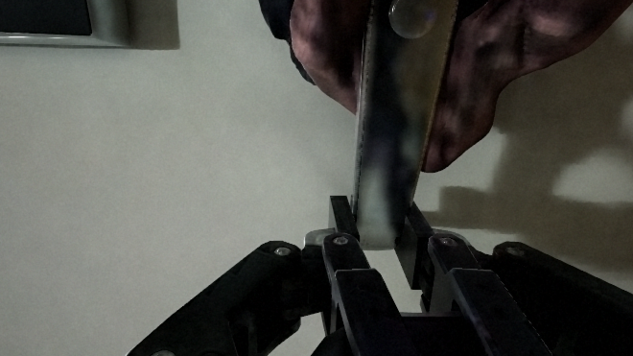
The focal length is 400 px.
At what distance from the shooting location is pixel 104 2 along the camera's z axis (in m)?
0.156

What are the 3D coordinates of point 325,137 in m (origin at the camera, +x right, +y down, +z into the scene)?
(0.004, -0.020, 0.199)

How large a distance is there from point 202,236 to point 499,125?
0.168 metres

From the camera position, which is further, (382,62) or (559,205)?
(559,205)

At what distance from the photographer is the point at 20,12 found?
0.151 m

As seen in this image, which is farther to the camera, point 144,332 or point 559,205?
point 144,332

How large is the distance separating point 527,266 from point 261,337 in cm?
8.0

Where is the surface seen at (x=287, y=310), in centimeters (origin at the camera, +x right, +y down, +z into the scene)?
(-0.9, 4.0, 11.9)

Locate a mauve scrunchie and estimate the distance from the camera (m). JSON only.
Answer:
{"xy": [513, 43], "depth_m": 0.122}

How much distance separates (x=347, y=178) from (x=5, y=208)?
0.601 ft

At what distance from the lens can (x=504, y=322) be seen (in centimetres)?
8.6

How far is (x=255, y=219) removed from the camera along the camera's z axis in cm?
21.8

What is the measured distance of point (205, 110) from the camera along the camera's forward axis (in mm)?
191

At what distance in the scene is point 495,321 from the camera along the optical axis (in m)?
0.086

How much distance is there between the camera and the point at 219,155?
0.201 metres

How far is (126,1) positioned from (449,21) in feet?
0.442

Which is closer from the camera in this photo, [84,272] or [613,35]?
[613,35]

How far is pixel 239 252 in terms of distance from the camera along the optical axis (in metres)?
0.227
